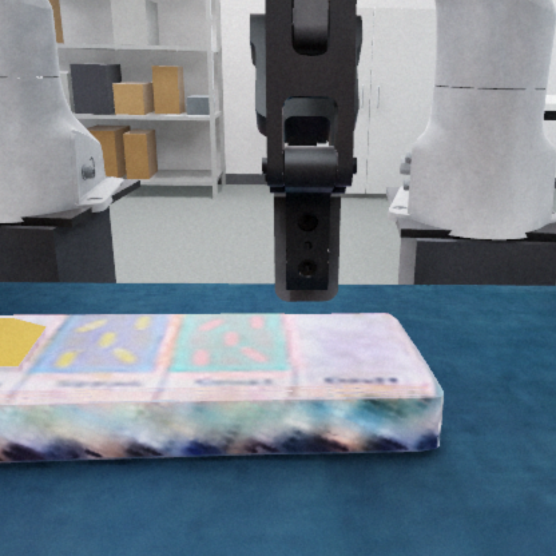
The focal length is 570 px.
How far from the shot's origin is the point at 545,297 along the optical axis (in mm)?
406

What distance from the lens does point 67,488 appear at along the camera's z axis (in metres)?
0.23

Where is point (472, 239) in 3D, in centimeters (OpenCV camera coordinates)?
(19.2, -3.8, 54.7)

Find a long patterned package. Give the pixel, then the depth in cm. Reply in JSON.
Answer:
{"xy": [136, 397], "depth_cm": 23.6}

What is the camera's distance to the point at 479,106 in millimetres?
511

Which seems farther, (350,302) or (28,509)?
(350,302)

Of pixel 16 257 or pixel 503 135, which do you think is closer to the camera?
pixel 503 135

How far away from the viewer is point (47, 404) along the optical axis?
0.23m

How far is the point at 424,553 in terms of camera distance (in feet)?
0.65

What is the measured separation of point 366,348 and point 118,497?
120 millimetres

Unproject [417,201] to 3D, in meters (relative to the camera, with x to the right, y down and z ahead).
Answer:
(0.145, -0.079, 0.575)

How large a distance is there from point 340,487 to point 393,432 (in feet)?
0.10

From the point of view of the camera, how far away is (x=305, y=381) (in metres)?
0.24

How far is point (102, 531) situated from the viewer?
0.21 metres

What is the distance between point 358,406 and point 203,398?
6.3cm

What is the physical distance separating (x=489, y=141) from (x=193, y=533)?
441mm

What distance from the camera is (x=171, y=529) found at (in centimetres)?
21.2

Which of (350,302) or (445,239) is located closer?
(350,302)
